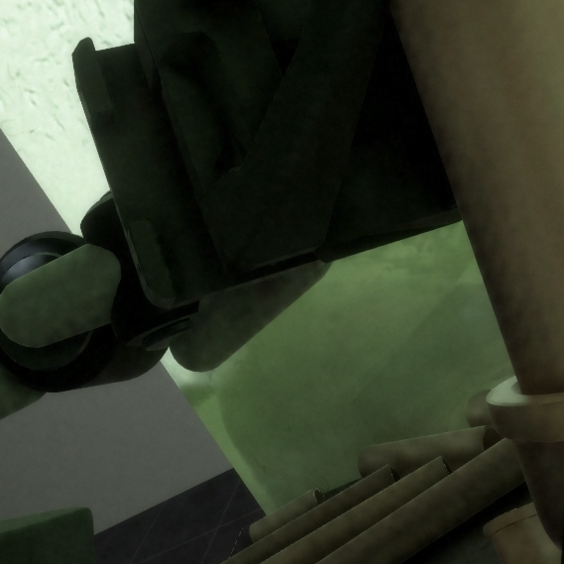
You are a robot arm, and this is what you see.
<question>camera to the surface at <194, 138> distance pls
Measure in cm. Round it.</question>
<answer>15cm</answer>
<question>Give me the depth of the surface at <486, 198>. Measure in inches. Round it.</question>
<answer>4in</answer>
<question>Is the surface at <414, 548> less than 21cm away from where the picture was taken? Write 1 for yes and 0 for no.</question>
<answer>0</answer>
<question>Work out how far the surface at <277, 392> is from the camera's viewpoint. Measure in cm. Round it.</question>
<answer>55cm</answer>
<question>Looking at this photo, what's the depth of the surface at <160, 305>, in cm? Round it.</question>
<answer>17cm</answer>
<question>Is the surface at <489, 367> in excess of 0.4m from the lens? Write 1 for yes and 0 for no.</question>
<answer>1</answer>
